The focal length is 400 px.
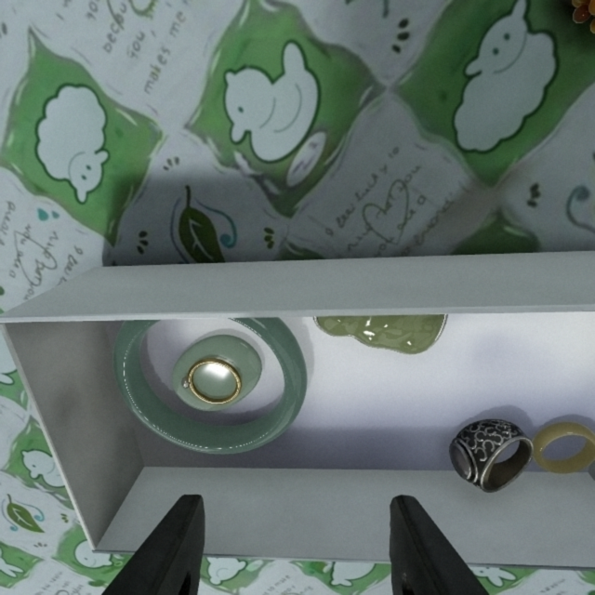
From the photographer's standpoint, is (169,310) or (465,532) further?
(465,532)

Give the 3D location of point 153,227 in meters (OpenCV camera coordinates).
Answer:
(-0.051, -0.025, 0.141)

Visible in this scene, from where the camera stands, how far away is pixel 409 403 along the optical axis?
0.153 m

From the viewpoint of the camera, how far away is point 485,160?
0.122 metres

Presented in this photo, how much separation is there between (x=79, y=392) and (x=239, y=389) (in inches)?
2.11

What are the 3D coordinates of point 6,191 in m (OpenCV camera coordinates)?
(-0.102, -0.037, 0.140)

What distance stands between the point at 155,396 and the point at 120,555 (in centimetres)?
12.6

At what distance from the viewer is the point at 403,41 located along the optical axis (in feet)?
0.366

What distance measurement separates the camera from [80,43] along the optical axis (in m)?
0.119

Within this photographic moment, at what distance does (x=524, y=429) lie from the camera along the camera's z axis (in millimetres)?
153

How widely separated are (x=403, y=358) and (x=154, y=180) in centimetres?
10.7

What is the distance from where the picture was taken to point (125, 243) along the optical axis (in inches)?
5.71

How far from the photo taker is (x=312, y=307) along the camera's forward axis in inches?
3.84

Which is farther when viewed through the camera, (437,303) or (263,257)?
(263,257)

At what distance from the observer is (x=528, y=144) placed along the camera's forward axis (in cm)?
12.0

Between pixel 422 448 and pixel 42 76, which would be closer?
pixel 42 76

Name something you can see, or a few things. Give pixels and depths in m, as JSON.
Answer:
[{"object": "green jade bangle", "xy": [124, 367], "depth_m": 0.142}, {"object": "pale green oval jewelry", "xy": [235, 352], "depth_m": 0.144}, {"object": "yellowish ring", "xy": [560, 467], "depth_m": 0.154}, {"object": "silver ring", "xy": [487, 442], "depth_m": 0.144}]

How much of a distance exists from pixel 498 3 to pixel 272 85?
0.210 ft
